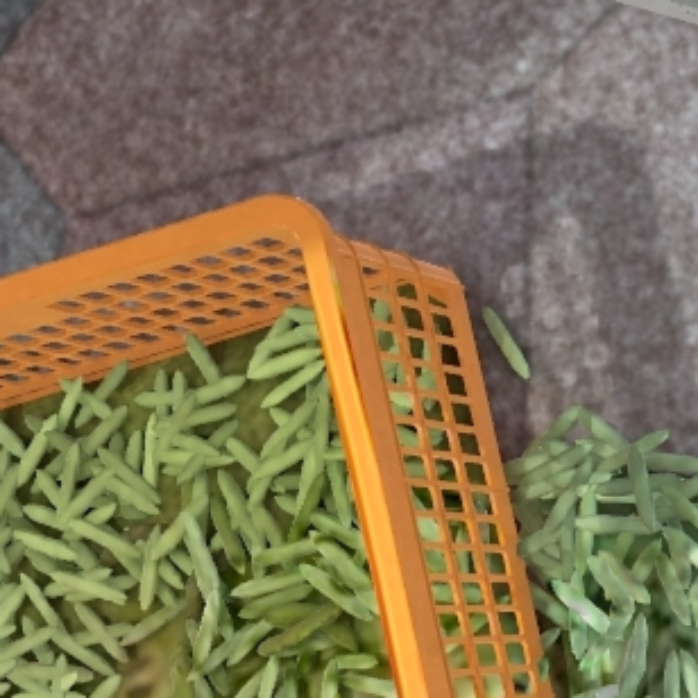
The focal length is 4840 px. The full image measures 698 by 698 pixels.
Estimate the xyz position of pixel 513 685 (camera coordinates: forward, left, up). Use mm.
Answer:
(2653, -90, -184)

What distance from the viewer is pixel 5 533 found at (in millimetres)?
2821

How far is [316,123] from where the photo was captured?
280.6 cm

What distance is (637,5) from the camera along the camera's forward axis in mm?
2657

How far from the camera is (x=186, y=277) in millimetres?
2657

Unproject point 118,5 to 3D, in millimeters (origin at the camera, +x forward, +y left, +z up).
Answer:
(2862, 136, 203)

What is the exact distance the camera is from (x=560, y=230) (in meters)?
2.742

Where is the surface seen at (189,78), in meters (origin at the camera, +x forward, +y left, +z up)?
(2.840, 0.094, 0.159)

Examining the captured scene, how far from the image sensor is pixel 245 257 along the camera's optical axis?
2.643 metres

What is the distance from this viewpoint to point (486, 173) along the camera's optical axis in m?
2.762

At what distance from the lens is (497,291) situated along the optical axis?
2.754 meters

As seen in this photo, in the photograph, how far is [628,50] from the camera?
273.4 centimetres
